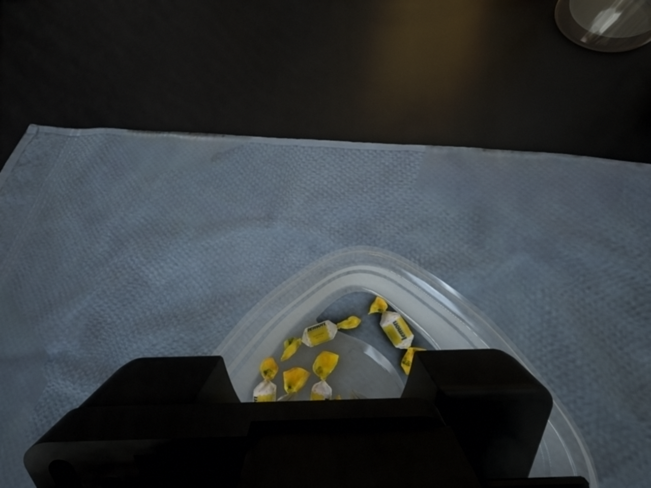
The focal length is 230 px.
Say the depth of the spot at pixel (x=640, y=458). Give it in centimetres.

about 13.8 centimetres

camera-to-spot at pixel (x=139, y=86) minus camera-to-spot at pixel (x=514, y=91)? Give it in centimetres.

about 4.4 centimetres

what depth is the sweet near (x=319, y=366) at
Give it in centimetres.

about 16.0 centimetres

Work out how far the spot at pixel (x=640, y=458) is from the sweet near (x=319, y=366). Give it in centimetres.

about 19.7 centimetres

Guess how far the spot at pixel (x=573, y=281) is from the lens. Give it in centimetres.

about 16.7 centimetres

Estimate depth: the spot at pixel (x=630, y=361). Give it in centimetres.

about 15.4 centimetres

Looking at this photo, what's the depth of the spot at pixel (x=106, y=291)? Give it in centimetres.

about 19.1 centimetres

